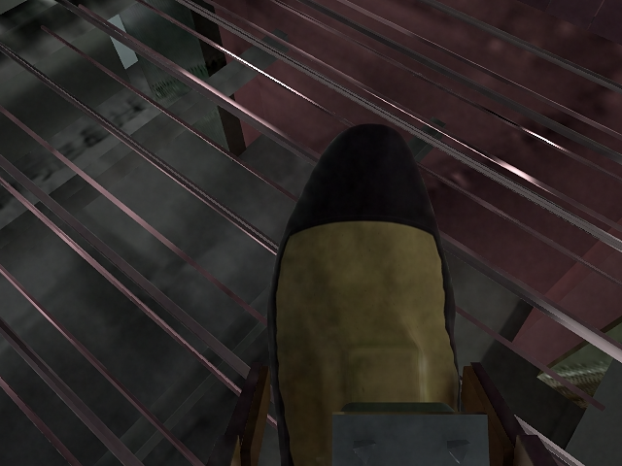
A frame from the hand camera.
Input: Tell me if the point at (x=223, y=117) is farther away than the point at (x=384, y=384).
Output: yes
Input: What distance separates the point at (x=414, y=393) from the camera?
Output: Roughly 0.138 m from the viewpoint.
Input: Tell me the distance between the camera and the point at (x=223, y=116).
Output: Maybe 1.063 m.
